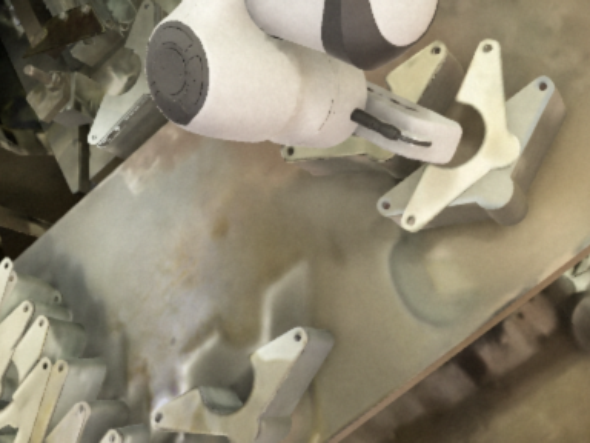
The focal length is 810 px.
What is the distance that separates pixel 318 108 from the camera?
62.8cm

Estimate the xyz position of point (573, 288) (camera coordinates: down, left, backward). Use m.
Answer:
(0.127, -0.530, -1.526)

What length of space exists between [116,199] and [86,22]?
0.843ft

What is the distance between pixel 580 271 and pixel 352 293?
815 mm

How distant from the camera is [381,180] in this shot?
2.854 feet

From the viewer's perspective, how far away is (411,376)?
2.646ft

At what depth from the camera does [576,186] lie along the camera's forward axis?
77.0 cm

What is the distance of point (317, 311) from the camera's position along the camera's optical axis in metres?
0.87

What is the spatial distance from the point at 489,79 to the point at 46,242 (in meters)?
0.63

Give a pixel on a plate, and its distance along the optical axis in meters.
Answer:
(406,80), 0.801 meters

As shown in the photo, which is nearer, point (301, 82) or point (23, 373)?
point (301, 82)

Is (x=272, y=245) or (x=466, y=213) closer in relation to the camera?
(x=466, y=213)

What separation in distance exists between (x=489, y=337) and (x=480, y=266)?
0.83m

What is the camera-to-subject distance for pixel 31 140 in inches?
46.10

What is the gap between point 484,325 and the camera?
0.79 m

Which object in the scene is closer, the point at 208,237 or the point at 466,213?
the point at 466,213

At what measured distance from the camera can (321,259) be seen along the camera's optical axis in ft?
2.90

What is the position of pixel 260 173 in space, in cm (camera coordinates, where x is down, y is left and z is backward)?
(-5.7, 4.0, -94.7)
